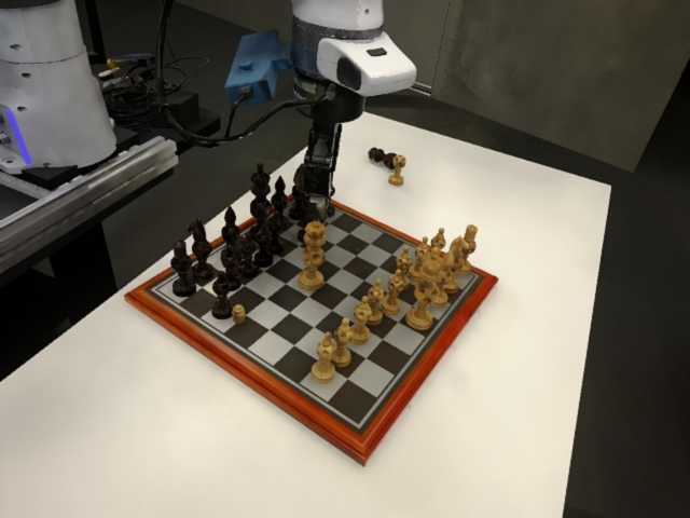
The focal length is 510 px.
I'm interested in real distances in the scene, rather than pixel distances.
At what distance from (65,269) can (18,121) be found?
0.896ft

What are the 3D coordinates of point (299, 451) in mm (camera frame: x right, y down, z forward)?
(-47, 199, 533)

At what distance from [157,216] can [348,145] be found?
1.220 m

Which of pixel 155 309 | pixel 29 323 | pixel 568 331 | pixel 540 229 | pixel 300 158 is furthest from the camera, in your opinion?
pixel 29 323

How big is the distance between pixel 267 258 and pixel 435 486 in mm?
366

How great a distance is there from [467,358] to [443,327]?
0.161ft

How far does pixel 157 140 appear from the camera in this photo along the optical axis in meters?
0.805

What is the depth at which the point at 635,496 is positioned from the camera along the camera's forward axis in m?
1.329

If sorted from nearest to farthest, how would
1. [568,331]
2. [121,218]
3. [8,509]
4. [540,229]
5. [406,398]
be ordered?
[8,509], [406,398], [568,331], [540,229], [121,218]

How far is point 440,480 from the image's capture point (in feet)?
1.721

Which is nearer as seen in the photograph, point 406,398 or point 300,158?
point 406,398

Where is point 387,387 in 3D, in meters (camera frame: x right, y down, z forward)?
(0.048, 0.147, 0.585)

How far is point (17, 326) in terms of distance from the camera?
1303 mm

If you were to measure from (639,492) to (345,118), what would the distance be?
53.09 inches

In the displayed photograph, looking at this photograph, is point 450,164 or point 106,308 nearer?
point 106,308

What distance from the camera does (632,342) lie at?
1.772 m

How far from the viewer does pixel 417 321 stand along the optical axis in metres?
0.659

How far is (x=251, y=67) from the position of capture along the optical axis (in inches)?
19.47

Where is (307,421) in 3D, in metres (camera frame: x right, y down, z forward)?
(-0.040, 0.173, 0.548)

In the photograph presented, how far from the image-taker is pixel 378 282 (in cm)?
62.4

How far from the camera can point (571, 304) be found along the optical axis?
76.0 centimetres

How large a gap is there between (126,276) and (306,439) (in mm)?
1411

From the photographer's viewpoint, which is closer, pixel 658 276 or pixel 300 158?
pixel 300 158
